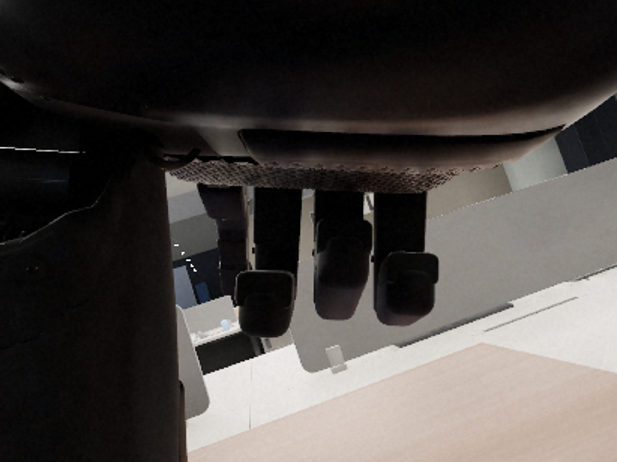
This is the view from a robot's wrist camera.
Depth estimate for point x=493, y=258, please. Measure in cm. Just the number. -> 119.4
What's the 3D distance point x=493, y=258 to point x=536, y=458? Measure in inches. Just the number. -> 41.1
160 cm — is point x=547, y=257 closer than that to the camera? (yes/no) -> yes
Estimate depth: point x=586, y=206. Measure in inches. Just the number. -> 49.4
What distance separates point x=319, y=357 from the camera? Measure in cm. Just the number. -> 109.2
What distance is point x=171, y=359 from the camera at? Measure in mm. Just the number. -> 66
